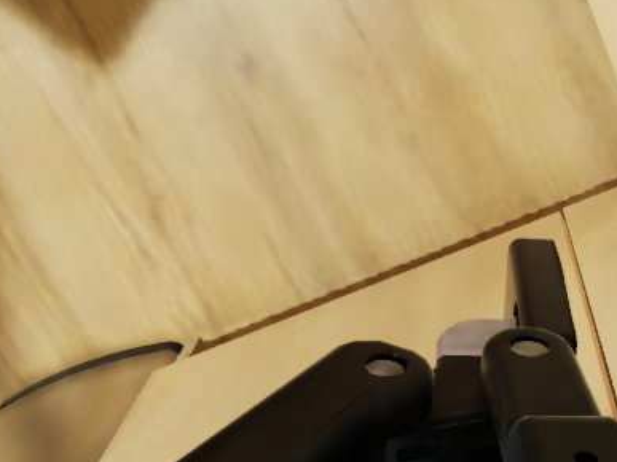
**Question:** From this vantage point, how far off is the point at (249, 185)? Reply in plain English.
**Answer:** The point at (249, 185) lies at roughly 1118 mm from the camera.

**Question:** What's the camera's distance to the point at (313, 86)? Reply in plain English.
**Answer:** The point at (313, 86) has a depth from the camera of 1068 mm.

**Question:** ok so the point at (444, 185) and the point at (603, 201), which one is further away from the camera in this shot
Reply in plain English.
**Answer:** Between the point at (444, 185) and the point at (603, 201), the greater distance from the camera belongs to the point at (444, 185).

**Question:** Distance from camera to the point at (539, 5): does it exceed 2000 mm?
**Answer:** no

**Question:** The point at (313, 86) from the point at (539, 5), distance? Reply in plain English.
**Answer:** Measured in 3D, the distance from the point at (313, 86) to the point at (539, 5) is 252 mm.

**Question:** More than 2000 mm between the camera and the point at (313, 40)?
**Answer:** no

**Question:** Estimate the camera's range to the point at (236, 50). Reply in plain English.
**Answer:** The z-distance from the camera to the point at (236, 50) is 1066 mm.

